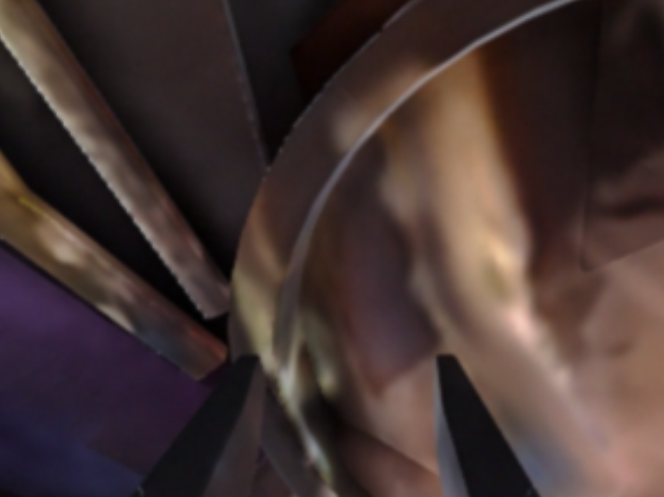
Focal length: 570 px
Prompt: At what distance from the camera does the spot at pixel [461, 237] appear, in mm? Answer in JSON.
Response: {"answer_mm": 147}

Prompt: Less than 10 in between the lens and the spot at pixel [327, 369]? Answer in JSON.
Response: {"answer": true}

